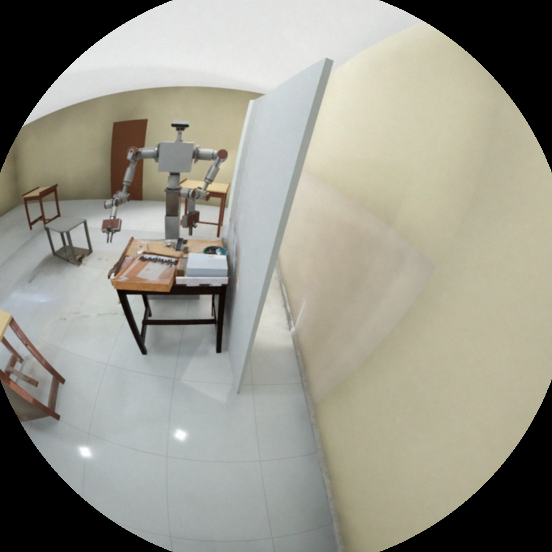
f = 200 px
the shallow orange-brown tray at (147, 276) distance from the white box at (212, 267) = 15 in
nearest pick (the shallow orange-brown tray at (147, 276), the spot at pixel (290, 414)) = the shallow orange-brown tray at (147, 276)
depth of the spot at pixel (86, 326) = 53 in
range delta the white box at (212, 267) minus the spot at pixel (282, 202) = 21 in
